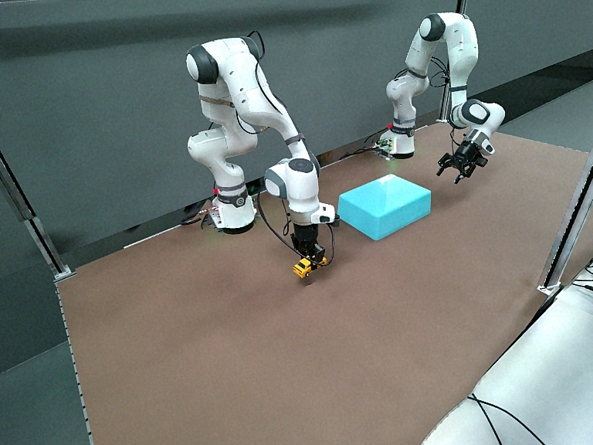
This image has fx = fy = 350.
Input: From where this photo was taken, how far away is the spot at pixel column 48, row 283, in m? Leave out the unit.
Output: 1.80
Input: Could you estimate how much farther the light blue storage box seen at column 394, row 205 is from the camera than the spot at pixel column 212, row 440, in m? Leave out the unit.
Output: 0.57
Input: Report the point-to-point distance between the light blue storage box seen at column 394, row 205 and the spot at pixel column 216, row 252. Answer in m. Leave out the unit.
Output: 0.71
Input: Tell which is farther away: the spot at pixel column 465, row 56 or the spot at pixel column 346, row 374.
Output: spot at pixel column 465, row 56
